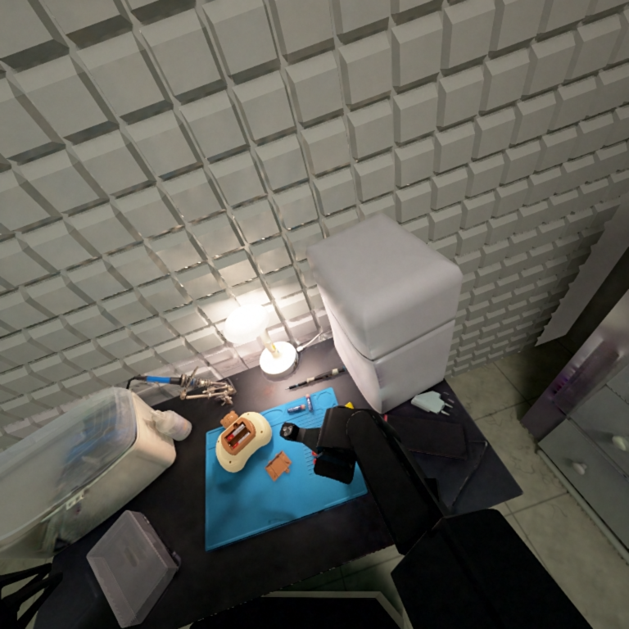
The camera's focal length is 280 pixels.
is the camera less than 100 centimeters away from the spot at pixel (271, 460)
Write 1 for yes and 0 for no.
1
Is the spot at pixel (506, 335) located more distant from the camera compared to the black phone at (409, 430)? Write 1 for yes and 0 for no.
1
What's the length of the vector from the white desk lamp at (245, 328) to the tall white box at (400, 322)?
31.6 centimeters.
